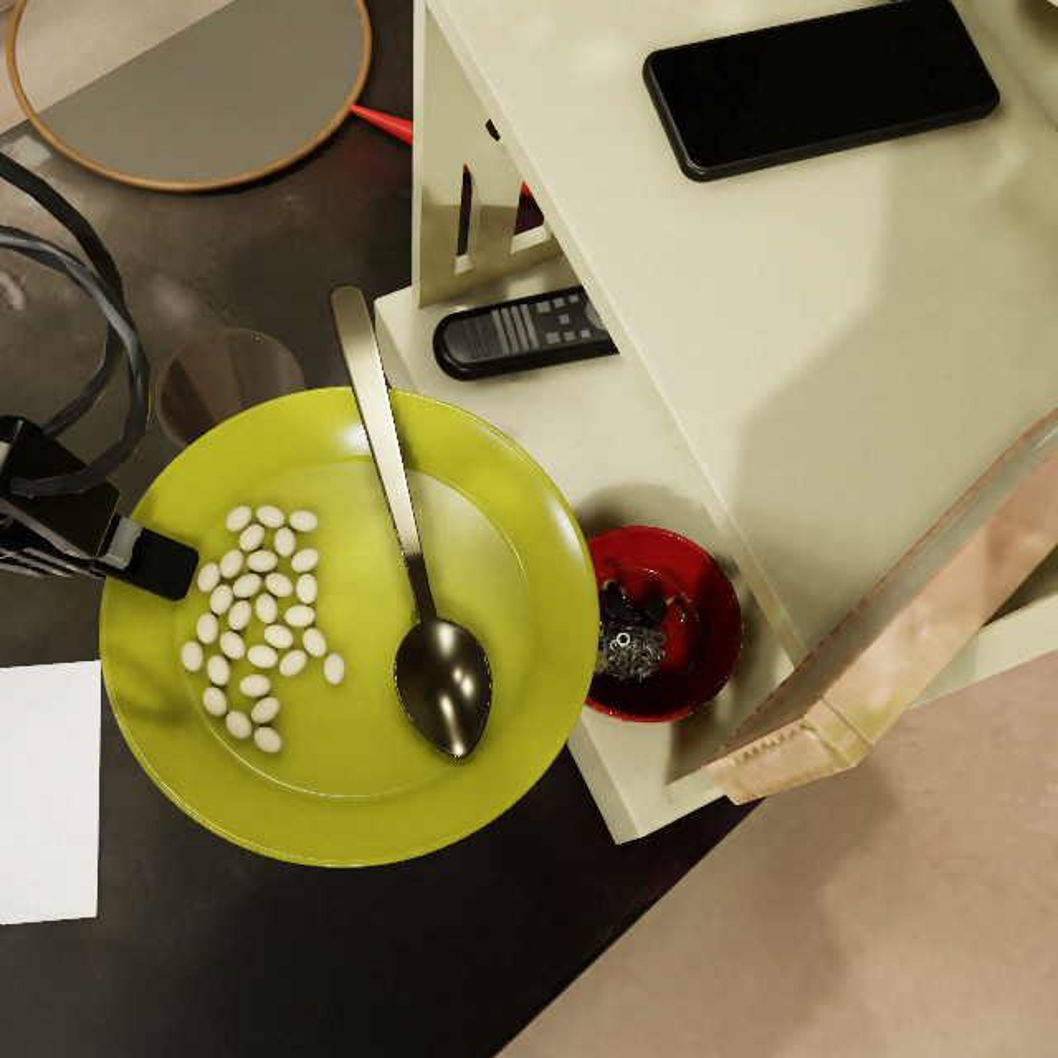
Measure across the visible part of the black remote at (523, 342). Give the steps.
Physical span ≈ 5.2 cm
Edge pixels: (516, 299), (529, 370)
Span in pixels = √((529 - 516)² + (370 - 299)²) = 72 px
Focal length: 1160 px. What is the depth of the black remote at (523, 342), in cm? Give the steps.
Depth = focal length · physical span / span in pixels = 1160 · 5.2 / 72 = 83.8 cm
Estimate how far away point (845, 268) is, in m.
0.502
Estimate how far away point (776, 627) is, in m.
0.462
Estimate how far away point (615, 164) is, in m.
0.507
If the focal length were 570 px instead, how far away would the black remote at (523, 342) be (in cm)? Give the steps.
Depth = focal length · physical span / span in pixels = 570 · 5.2 / 72 = 41.2 cm
